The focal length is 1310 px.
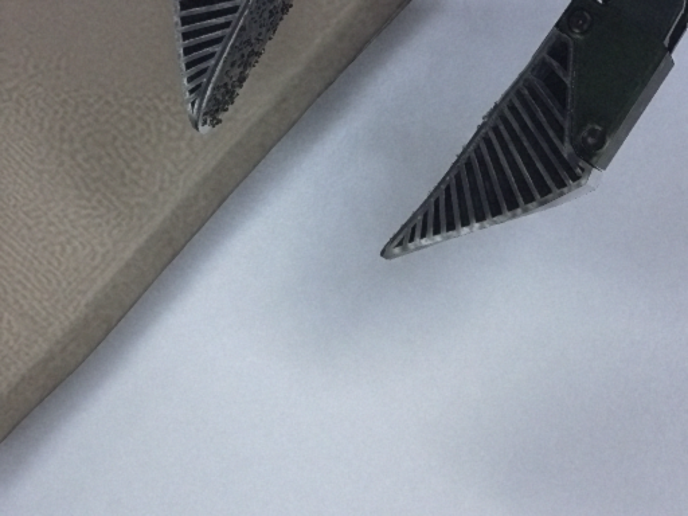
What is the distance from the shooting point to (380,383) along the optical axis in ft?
1.17

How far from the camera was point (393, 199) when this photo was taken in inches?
14.86

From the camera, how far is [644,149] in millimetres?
380

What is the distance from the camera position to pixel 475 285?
36.7cm

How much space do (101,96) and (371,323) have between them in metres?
0.10

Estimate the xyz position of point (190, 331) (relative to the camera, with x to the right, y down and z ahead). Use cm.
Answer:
(-4.3, 2.0, 36.5)

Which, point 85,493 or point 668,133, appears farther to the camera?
point 668,133

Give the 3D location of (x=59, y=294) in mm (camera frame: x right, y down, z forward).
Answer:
(-78, 10, 361)

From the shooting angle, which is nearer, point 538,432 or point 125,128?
point 538,432

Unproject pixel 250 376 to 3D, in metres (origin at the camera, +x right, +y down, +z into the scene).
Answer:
(-0.026, 0.033, 0.359)

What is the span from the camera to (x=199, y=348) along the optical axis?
363 mm

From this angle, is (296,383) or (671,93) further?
(671,93)

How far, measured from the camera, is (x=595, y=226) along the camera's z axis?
37.2 centimetres

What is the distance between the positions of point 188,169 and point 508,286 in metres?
0.10

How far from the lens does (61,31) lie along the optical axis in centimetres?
39.1

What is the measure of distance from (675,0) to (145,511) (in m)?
0.19

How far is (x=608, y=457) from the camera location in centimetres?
34.8

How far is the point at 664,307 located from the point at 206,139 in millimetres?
138

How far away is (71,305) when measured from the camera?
359 mm

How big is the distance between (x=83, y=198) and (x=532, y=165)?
134 mm
